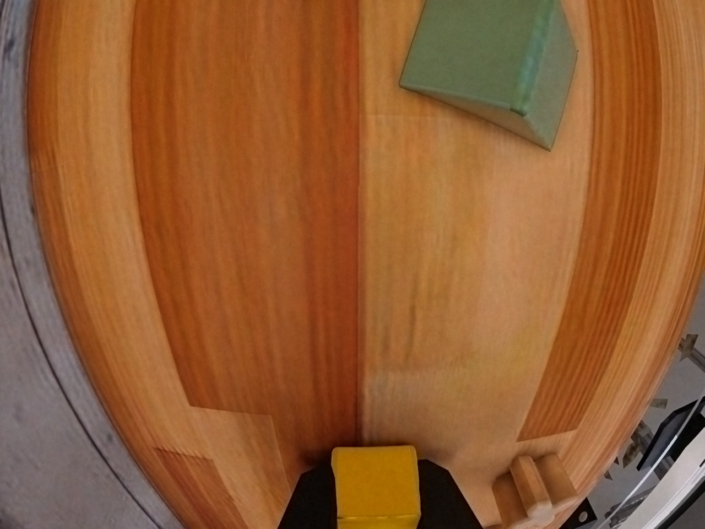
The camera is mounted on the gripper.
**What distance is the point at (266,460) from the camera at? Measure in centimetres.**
about 10.9 centimetres

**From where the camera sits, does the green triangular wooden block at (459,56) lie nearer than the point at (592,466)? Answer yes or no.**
yes

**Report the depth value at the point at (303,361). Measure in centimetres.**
about 9.1 centimetres

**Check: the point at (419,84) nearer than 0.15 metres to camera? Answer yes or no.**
yes

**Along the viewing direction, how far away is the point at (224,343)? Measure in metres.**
about 0.090 metres

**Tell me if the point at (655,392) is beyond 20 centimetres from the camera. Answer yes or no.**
no

